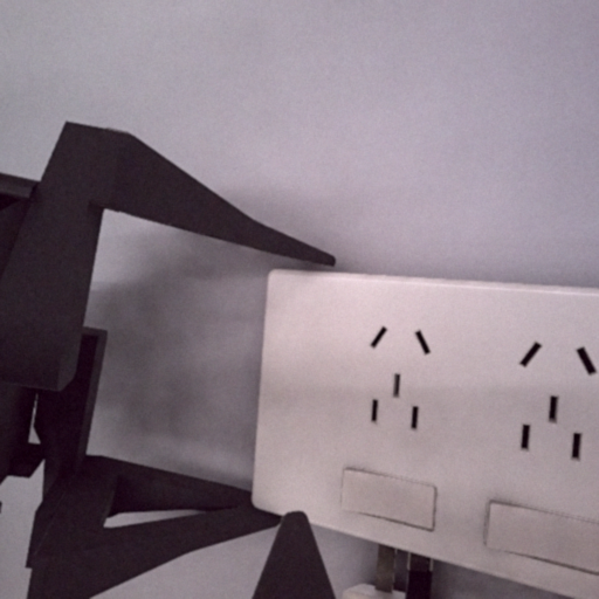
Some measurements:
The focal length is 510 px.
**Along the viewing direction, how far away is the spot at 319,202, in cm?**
Roughly 19.6 centimeters.

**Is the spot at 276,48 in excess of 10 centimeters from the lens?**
yes

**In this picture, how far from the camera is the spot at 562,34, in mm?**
That's 162 millimeters.

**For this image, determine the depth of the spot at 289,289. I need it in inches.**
Looks like 6.9 inches.

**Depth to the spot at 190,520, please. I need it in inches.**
Somewhere near 6.5 inches.

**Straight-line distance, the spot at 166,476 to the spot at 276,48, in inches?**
6.9 inches or so.

